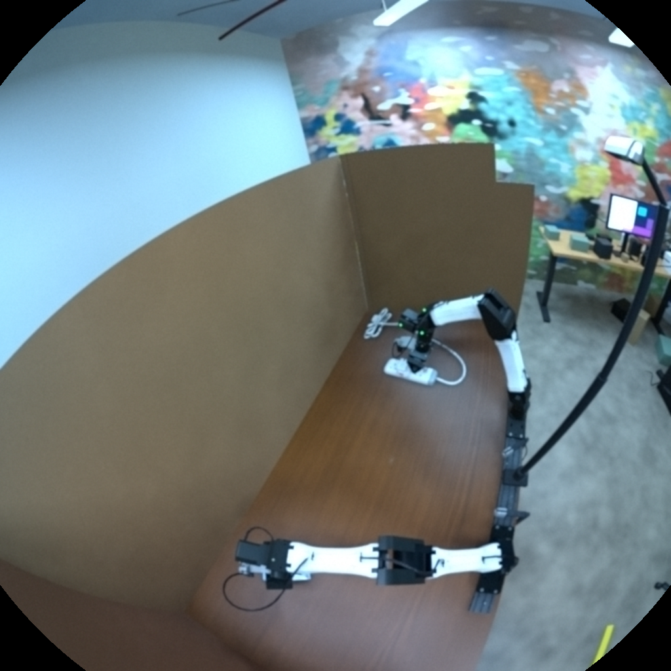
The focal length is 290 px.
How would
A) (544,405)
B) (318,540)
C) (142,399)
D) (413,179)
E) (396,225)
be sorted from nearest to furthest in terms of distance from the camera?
(142,399) → (318,540) → (413,179) → (396,225) → (544,405)

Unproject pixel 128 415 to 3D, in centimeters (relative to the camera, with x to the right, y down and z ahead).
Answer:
(-40.6, 15.7, 44.8)

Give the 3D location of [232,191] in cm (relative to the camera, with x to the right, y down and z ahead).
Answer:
(-80.1, -112.8, 195.9)

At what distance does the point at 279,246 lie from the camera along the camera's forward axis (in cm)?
81.7

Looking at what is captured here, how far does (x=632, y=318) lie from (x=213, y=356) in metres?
0.844

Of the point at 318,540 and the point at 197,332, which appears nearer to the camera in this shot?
the point at 197,332

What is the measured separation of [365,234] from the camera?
1.253 meters

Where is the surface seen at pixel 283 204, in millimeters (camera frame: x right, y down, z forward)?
(-157, -394, 798)

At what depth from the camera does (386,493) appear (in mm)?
783

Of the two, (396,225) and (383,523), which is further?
(396,225)

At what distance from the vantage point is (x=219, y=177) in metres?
1.811

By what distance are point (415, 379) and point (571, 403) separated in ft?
4.731

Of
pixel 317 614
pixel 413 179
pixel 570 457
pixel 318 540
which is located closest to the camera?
pixel 317 614

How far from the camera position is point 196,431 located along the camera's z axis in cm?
61.3

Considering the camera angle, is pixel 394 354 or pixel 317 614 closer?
pixel 317 614

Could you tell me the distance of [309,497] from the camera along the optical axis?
0.818 metres

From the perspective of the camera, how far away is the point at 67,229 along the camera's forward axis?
932 mm

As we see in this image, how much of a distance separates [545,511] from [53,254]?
9.461 feet

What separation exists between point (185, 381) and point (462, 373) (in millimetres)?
982

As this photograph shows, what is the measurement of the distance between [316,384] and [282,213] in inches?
25.81

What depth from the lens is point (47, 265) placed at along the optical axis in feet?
2.848

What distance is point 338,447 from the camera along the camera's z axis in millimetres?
945

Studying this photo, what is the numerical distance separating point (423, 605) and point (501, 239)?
1292 mm
